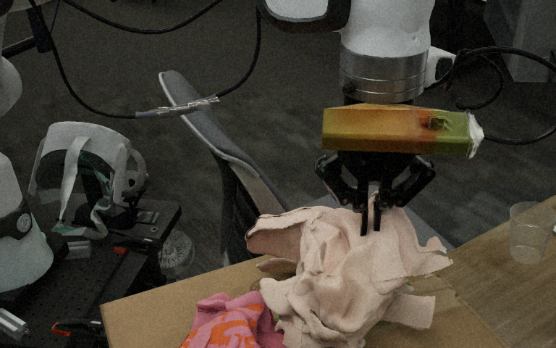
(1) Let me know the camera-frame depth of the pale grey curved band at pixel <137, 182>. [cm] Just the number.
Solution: 136
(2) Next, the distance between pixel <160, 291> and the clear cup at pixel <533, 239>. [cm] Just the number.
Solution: 75
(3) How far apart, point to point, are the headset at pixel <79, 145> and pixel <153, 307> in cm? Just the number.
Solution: 46
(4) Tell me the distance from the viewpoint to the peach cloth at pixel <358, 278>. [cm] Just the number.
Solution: 72
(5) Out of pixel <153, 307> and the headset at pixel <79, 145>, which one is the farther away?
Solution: headset at pixel <79, 145>
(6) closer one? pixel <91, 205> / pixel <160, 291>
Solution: pixel <160, 291>
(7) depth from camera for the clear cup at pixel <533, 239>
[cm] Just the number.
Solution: 128
